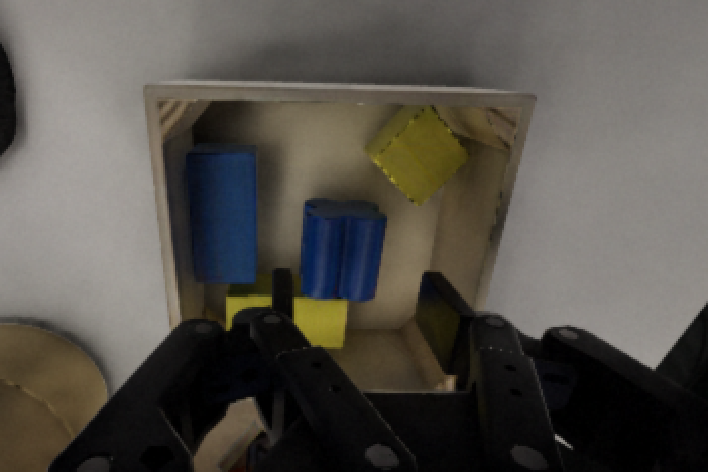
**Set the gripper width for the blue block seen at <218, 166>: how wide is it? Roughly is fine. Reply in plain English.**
The estimated width of the blue block seen at <218, 166> is 1in.

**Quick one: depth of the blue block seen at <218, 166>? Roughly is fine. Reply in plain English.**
The scene depth at the blue block seen at <218, 166> is 7in.

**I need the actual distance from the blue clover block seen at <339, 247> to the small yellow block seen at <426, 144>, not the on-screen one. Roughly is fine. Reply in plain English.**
The blue clover block seen at <339, 247> and the small yellow block seen at <426, 144> are 2in apart.

